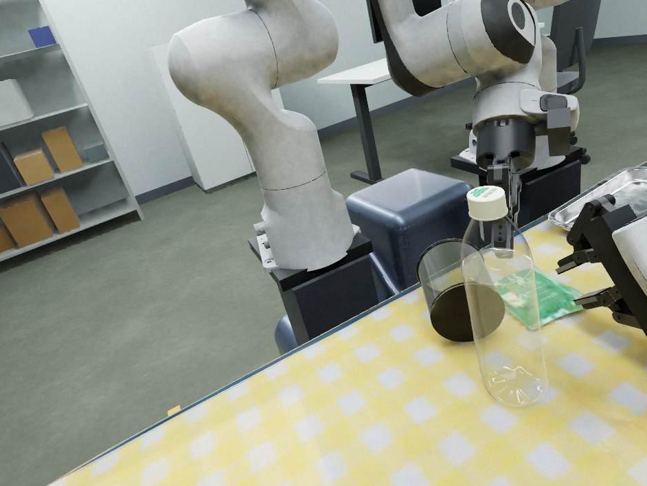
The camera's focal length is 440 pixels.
**If I'm looking through this camera, how far away is the spot at pixel <297, 128> (centimeters)? Answer in a sentence.**
The range from the camera to the spot at pixel <297, 128> is 63.7 cm.

**Please tell me the depth of the clear bottle at <520, 373> as seen from the camera. In centimeters, please. Answer in a sentence.**
The clear bottle at <520, 373> appears at a camera distance of 39.7 cm.

**Which of these two is further from the camera: the spot at pixel <393, 399>, the spot at pixel <227, 71>? Answer in a sentence.**
Depth comparison of the spot at pixel <393, 399> and the spot at pixel <227, 71>: the farther is the spot at pixel <227, 71>.

**In this image, which is closer: the spot at pixel <420, 344> or the spot at pixel <341, 322>? Answer in a sentence.**
Out of the spot at pixel <420, 344> and the spot at pixel <341, 322>, closest to the camera is the spot at pixel <420, 344>.

**Length of the straight line joining the spot at pixel <393, 399> and the clear bottle at <520, 373> (centimeters)? Answer in a sentence.**
From the spot at pixel <393, 399> to the clear bottle at <520, 373> it is 13.4 cm.

**What is the distance between the camera and the spot at pixel <622, 300> (centimeters)? Answer in a sentence.**
The depth at the spot at pixel <622, 300> is 42.2 cm.

**Quick sanity check: the spot at pixel <268, 431> more than 20 cm out from the camera? (yes/no)**
yes

